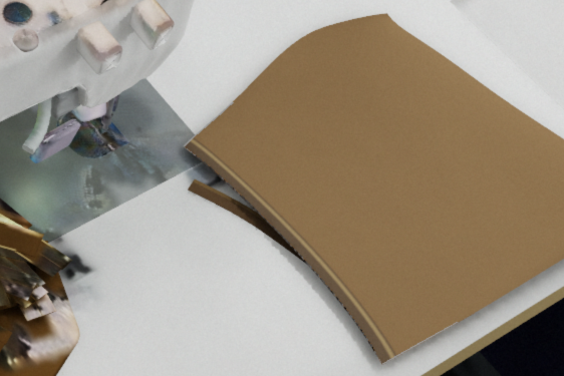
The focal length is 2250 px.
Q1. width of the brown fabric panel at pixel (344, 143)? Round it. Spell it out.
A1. One foot

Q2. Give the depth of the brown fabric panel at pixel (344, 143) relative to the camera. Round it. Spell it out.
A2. Seven feet

